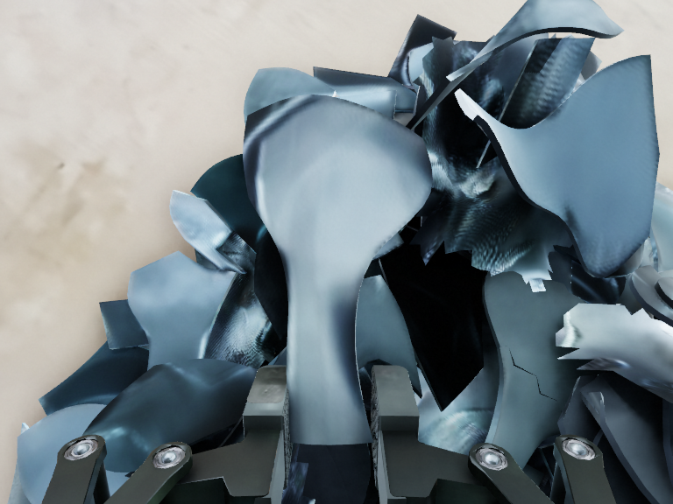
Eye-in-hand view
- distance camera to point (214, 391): 5.2 in
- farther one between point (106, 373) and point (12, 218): Point (12, 218)
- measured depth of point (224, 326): 6.8 in
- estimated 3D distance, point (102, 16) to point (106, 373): 7.0 in
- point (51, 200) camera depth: 7.8 in
